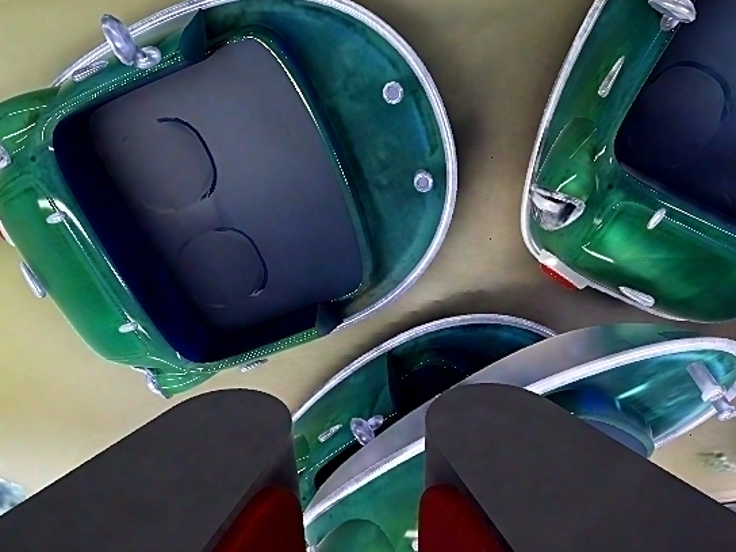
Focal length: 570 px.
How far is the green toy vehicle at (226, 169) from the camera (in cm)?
21.5
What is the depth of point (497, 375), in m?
0.185
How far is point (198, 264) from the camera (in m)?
0.240
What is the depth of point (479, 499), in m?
0.063
